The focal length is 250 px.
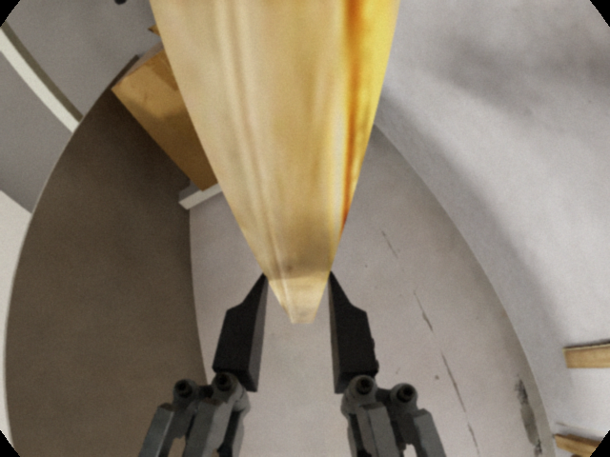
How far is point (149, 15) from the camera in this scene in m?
0.568

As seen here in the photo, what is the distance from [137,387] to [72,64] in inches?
46.53

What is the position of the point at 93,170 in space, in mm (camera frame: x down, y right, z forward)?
(-122, -448, 393)

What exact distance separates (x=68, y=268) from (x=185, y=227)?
1.463 ft

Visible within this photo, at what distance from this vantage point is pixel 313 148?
0.044 m

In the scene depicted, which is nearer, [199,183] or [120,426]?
[120,426]

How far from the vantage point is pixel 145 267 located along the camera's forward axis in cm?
47.3

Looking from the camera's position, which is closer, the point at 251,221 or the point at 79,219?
the point at 251,221

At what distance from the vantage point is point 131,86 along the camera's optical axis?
1.272ft

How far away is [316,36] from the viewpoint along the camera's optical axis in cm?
2.5

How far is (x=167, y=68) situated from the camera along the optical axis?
1.297 feet

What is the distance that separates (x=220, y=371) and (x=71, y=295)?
38.8cm

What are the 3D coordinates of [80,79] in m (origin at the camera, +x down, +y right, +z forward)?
(-0.627, -0.943, 0.620)

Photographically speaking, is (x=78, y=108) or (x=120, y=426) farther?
(x=78, y=108)

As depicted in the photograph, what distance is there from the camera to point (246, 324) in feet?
0.285

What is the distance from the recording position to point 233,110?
0.118 feet

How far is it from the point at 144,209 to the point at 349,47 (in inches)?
25.82
